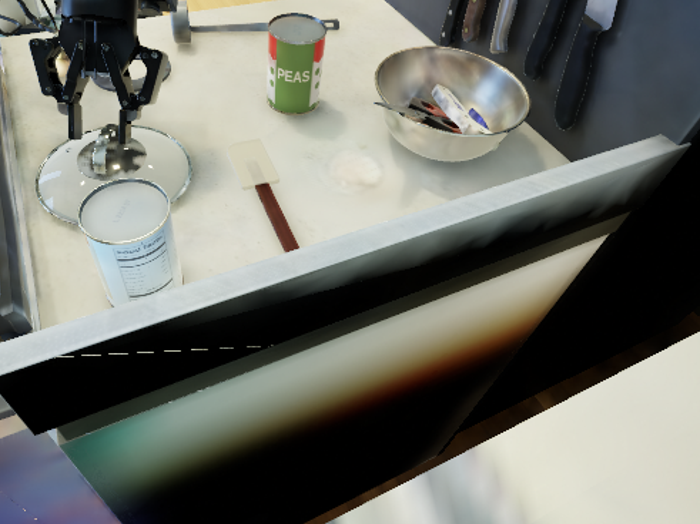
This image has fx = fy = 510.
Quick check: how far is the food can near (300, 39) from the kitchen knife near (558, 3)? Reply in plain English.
Roughly 0.315 metres.

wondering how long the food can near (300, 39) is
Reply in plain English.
It's 0.134 metres long.

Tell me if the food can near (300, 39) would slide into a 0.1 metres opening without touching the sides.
Yep.

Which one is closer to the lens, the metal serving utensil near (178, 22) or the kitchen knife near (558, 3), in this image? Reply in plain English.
The nearer one is the kitchen knife.

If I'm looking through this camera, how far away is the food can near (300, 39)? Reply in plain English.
The food can near (300, 39) sits about 0.646 metres away.

